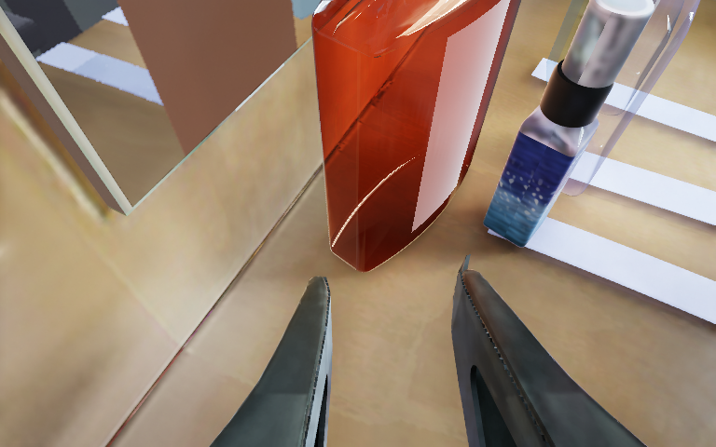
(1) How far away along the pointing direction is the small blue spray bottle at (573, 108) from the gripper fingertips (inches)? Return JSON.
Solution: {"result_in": 1.5}
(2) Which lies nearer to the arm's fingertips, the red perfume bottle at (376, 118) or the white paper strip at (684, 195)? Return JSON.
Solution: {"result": "red perfume bottle"}
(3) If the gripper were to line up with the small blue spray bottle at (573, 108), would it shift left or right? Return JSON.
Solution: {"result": "right"}
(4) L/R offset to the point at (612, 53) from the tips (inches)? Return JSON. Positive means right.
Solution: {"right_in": 1.9}
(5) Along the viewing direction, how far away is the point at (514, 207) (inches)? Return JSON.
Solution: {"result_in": 5.7}
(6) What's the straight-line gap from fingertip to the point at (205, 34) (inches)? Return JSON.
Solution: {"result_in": 2.6}
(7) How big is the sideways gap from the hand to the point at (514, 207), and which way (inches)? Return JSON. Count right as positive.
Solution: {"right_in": 1.7}
